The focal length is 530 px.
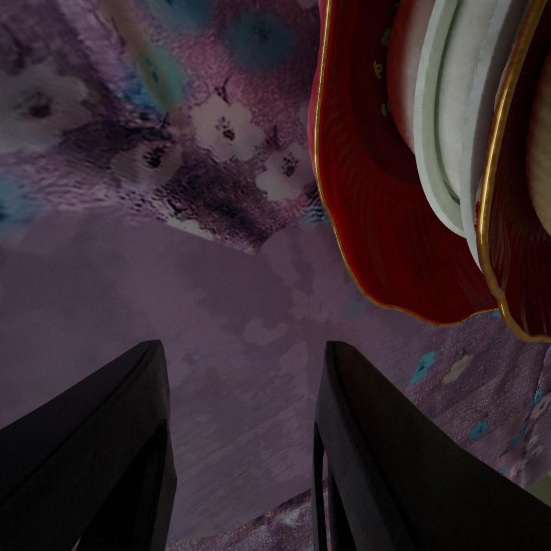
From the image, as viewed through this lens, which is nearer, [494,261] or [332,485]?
[332,485]

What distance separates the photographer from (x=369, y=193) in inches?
8.59

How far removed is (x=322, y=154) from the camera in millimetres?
175

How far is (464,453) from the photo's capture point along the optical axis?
0.148 feet

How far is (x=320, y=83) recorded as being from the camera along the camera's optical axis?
134mm

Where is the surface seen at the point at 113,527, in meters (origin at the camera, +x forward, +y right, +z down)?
(0.068, -0.021, 0.032)

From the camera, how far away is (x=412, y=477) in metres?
0.041

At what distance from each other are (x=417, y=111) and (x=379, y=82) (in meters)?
0.049

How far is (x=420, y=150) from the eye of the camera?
0.539ft

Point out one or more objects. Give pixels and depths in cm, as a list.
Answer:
- white bowl (416, 91): 15.4 cm

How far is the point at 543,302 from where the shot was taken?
0.180 metres

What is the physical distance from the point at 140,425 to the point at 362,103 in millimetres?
167

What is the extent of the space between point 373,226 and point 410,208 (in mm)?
33

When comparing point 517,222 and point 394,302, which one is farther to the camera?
point 394,302

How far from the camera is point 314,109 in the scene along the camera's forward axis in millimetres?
143

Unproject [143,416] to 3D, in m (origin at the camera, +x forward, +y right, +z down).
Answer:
(0.065, -0.016, 0.018)

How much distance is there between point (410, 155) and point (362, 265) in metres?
0.064

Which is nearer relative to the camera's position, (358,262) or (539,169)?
(539,169)
